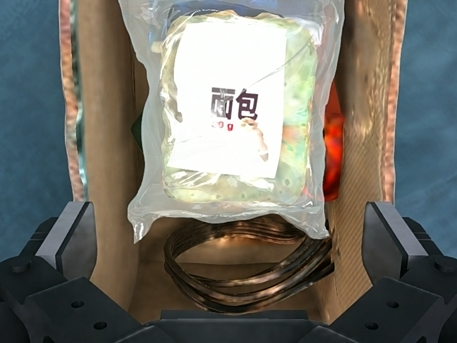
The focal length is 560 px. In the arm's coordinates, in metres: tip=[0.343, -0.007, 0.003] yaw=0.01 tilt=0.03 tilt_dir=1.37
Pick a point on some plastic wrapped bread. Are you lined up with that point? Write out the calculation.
Plastic wrapped bread: at (218, 112)
Where the gripper would land: (225, 154)
Error right in the image ≈ -0.004 m
Error up in the image ≈ 0.019 m
Image right, in the arm's axes = (cos(yaw), sin(yaw)) = (cos(0.01), sin(0.01)) = (1.000, 0.010)
Image up, in the arm's axes = (-sin(yaw), cos(yaw)) = (-0.010, 1.000)
Move = error right × image right + error up × image up = -0.004 × (1.000, 0.010) + 0.019 × (-0.010, 1.000) = (-0.004, 0.019) m
New position = tip + move = (0.343, -0.007) + (-0.004, 0.019) = (0.339, 0.012) m
Distance to move = √((-0.004)² + 0.019²) = 0.019 m
Lined up (within 0.02 m)? 0.019 < 0.02, so yes
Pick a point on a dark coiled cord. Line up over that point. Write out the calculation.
Dark coiled cord: at (267, 233)
Where the gripper would land: (225, 154)
Error right in the image ≈ 0.032 m
Error up in the image ≈ -0.098 m
Image right, in the arm's axes = (cos(yaw), sin(yaw)) = (cos(0.01), sin(0.01)) = (1.000, 0.010)
Image up, in the arm's axes = (-sin(yaw), cos(yaw)) = (-0.010, 1.000)
Move = error right × image right + error up × image up = 0.032 × (1.000, 0.010) + (-0.098) × (-0.010, 1.000) = (0.033, -0.098) m
New position = tip + move = (0.343, -0.007) + (0.033, -0.098) = (0.376, -0.105) m
Distance to move = √(0.033² + (-0.098)²) = 0.103 m
Lined up before moving (within 0.02 m)? 0.103 ≥ 0.02, so no
